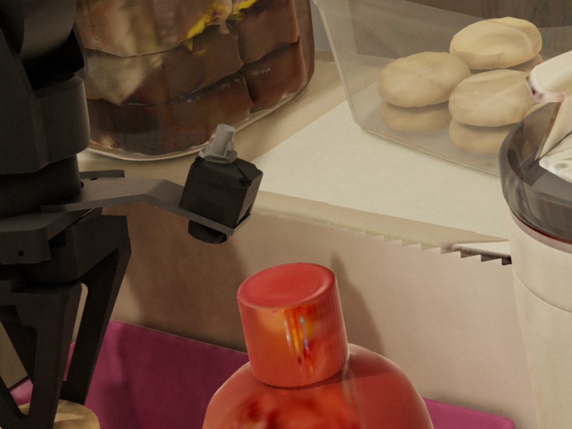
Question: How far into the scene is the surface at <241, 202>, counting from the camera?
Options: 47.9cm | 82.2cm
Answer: 82.2cm

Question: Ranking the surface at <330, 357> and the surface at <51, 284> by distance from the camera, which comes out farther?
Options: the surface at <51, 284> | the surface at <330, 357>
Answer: the surface at <51, 284>

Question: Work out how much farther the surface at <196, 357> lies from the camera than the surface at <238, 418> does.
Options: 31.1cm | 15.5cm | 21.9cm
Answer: 31.1cm

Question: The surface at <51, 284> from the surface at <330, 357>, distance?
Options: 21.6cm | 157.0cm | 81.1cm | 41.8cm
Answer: 21.6cm

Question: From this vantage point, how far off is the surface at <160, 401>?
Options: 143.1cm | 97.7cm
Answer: 97.7cm

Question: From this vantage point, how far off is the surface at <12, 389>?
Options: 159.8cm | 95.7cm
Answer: 95.7cm

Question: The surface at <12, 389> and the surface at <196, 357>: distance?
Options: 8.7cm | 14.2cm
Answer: 8.7cm

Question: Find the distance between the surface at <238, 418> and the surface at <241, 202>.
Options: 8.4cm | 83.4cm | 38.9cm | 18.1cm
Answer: 18.1cm

